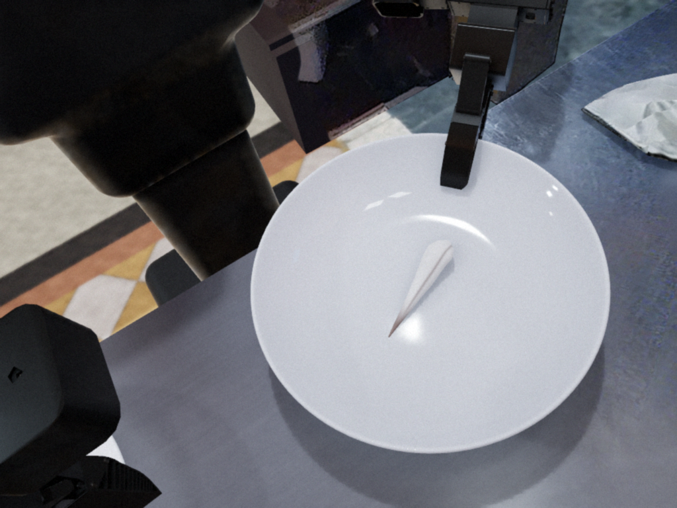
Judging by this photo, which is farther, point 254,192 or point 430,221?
point 254,192

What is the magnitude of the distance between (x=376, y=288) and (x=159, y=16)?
327mm

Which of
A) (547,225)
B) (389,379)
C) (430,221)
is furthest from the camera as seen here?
(430,221)

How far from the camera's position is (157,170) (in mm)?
663

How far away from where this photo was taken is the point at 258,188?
0.801 m

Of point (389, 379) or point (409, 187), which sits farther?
point (409, 187)

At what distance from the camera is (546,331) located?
0.461 meters

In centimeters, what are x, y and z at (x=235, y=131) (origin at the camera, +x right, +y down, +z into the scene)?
(-13.4, -15.9, 69.5)

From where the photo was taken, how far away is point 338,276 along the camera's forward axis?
53.2cm

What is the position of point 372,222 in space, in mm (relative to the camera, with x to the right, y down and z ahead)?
(35, -33, 555)

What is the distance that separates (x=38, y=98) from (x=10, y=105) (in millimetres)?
23

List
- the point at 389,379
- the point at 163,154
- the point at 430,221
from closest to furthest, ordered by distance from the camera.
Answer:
the point at 389,379 < the point at 430,221 < the point at 163,154

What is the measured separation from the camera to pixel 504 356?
0.463m

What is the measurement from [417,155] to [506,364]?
0.753ft

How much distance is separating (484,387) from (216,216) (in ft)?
1.596

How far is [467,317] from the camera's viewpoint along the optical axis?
1.614 feet

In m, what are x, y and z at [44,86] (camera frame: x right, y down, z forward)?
(-0.266, -0.151, 0.483)

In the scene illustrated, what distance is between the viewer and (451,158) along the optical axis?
52.5cm

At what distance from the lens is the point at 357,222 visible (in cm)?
55.5

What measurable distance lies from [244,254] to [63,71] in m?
0.450

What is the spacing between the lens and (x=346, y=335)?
49.9 centimetres

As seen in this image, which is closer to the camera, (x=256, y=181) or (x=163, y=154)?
(x=163, y=154)

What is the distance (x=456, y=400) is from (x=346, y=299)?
14.0 centimetres
